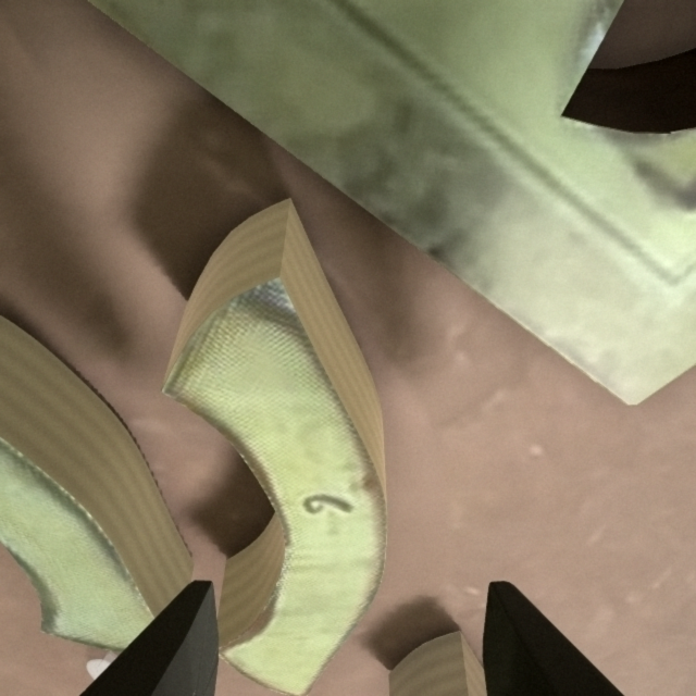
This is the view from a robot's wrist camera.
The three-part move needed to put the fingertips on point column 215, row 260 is 18 mm to the left, 48 mm up and 16 mm forward.
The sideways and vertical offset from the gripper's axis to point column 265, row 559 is 15 mm to the left and 12 mm down.
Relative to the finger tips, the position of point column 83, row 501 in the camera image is higher.
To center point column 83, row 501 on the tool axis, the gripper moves 40 mm to the left and 13 mm up.
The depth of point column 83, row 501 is 110 mm.
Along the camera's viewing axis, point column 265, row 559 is 136 mm out.
